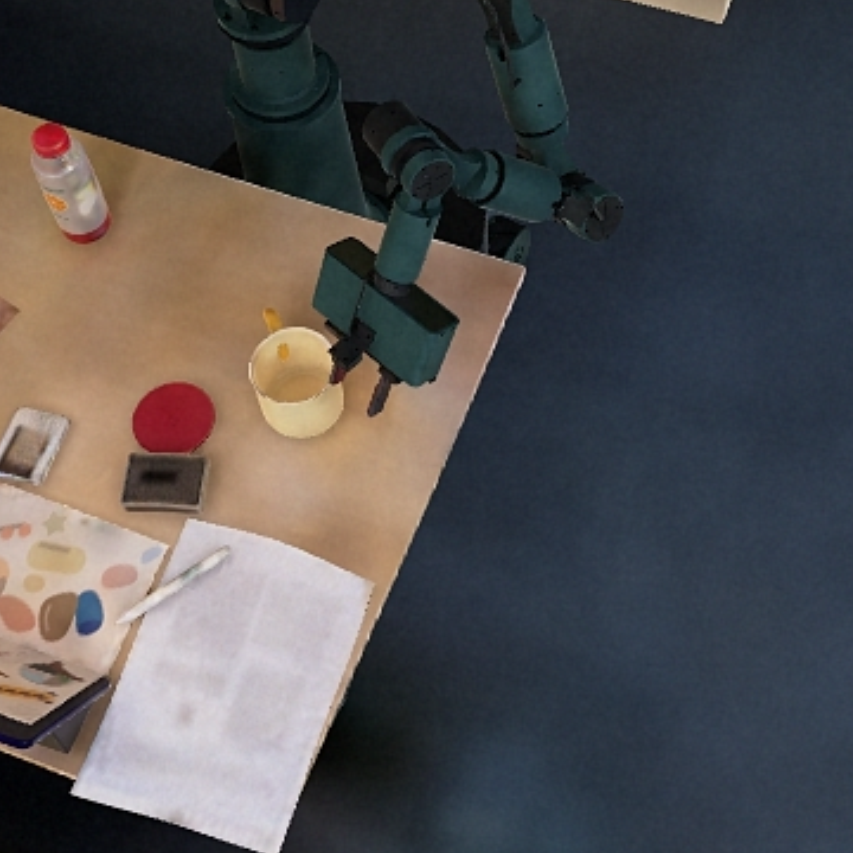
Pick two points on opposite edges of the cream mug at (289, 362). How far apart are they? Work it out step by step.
Actual size ≈ 14.5 cm
Edge pixels: (276, 310), (309, 435)
Size in the image = √((309 - 276)² + (435 - 310)²) = 129 px
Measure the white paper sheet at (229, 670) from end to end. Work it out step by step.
Actual size ≈ 30.3 cm
Edge pixels: (174, 824), (277, 540)
Size in the image = √((277 - 174)² + (824 - 540)²) = 302 px
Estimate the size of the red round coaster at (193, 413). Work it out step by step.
Actual size ≈ 9.3 cm
Edge pixels: (133, 417), (215, 417)
Size in the image = 215 - 133 = 82 px
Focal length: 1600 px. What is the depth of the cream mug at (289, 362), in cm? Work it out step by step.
Depth = focal length × actual size / size in the image = 1600 × 14.5 / 129 = 179.8 cm
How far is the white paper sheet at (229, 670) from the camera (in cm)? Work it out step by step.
Depth = focal length × actual size / size in the image = 1600 × 30.3 / 302 = 160.5 cm
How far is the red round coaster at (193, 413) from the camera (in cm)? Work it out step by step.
Depth = focal length × actual size / size in the image = 1600 × 9.3 / 82 = 181.5 cm
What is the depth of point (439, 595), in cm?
246.4
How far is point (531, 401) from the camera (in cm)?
264.3
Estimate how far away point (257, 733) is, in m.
1.611
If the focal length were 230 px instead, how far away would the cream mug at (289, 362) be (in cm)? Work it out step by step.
Depth = focal length × actual size / size in the image = 230 × 14.5 / 129 = 25.9 cm
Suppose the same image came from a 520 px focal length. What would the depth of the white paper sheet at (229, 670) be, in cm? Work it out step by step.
Depth = focal length × actual size / size in the image = 520 × 30.3 / 302 = 52.2 cm
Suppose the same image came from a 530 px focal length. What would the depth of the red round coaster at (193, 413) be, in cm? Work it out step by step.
Depth = focal length × actual size / size in the image = 530 × 9.3 / 82 = 60.1 cm
